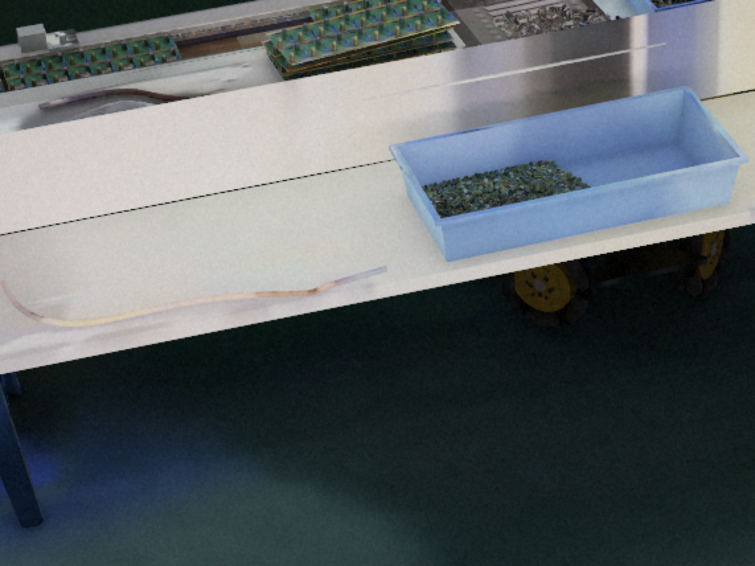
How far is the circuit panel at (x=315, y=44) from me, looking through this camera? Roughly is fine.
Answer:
That's 11 ft.
